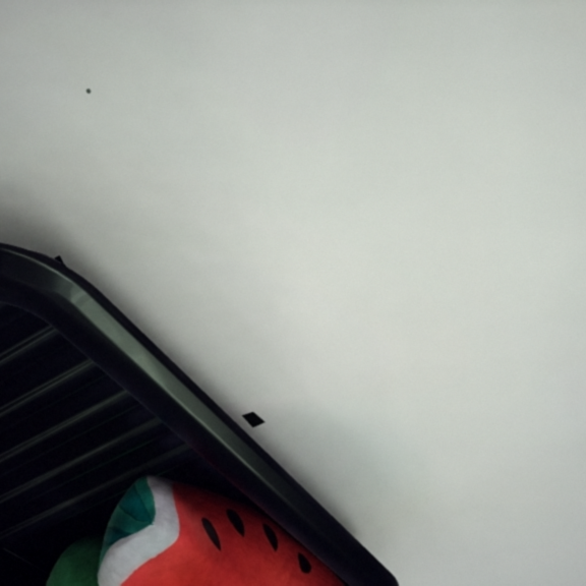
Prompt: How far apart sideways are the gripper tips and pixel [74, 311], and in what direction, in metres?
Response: Left 0.06m.

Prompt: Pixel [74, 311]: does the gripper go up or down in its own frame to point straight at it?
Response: Down.

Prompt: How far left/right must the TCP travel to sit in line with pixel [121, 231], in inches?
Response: Left 2in.

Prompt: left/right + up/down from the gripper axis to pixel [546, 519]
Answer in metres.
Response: Right 0.11m and down 0.16m.

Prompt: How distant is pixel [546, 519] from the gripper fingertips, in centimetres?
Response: 25cm.

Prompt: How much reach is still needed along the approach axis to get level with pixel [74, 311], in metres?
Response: 0.08m.

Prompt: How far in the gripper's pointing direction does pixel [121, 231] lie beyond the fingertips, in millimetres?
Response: 110mm.

